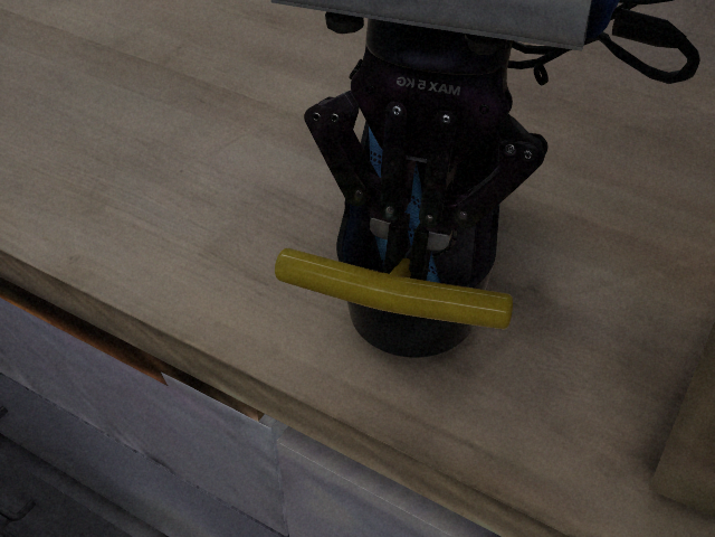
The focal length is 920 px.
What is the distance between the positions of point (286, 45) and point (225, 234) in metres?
0.249

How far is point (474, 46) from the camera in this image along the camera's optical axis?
391 millimetres

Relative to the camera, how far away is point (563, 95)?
763mm

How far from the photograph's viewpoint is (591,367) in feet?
1.842

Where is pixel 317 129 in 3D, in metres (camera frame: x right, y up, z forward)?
(-0.021, 0.075, 0.495)

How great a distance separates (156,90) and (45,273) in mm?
220

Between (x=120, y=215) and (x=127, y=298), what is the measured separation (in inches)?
3.33

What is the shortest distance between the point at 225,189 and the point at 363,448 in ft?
0.789

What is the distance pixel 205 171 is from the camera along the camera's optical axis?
2.299 ft

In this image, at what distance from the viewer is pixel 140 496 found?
817 mm

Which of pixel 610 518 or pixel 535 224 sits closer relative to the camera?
pixel 610 518

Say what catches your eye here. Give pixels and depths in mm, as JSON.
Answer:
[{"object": "drawer", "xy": [246, 481], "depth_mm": 671}, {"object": "yellow wrench", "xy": [487, 310], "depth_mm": 473}]

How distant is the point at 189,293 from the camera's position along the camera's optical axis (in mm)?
611

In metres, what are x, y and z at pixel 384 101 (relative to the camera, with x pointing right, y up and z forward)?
(0.014, 0.087, 0.482)

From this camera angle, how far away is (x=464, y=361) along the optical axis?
566 millimetres

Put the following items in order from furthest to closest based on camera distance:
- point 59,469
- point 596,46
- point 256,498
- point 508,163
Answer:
point 59,469 > point 596,46 > point 256,498 > point 508,163

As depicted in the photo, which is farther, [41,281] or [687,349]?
[41,281]

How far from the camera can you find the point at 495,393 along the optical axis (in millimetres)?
549
